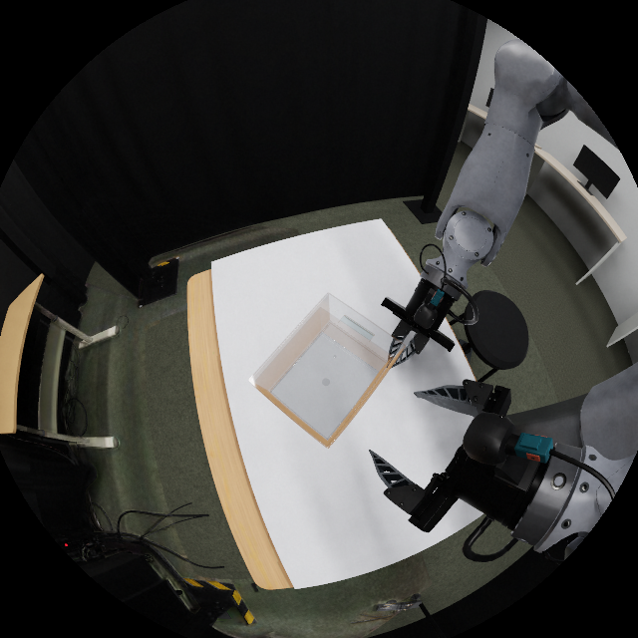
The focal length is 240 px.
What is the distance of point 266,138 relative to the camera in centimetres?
102.2

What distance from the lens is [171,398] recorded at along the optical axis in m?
1.08

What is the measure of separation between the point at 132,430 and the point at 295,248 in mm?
1380

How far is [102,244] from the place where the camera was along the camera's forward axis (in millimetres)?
1004

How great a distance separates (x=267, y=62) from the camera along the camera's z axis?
63.0 cm

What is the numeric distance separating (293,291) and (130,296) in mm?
1623

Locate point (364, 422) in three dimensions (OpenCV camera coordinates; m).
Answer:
(0.084, 0.191, 0.406)

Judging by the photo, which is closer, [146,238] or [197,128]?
[197,128]

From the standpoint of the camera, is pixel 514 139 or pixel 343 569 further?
pixel 343 569

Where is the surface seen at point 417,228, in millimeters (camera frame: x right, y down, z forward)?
(737, -677, 1593)

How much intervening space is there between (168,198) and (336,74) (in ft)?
3.95

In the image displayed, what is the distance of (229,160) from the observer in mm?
1093

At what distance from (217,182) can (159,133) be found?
19.34 inches

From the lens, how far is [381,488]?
0.35 meters

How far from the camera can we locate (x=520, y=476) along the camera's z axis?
0.08 meters

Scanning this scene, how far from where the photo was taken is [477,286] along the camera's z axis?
135.6 cm

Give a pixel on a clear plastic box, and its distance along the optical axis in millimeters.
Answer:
[344,376], 332 millimeters

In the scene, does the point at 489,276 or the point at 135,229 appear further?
the point at 489,276
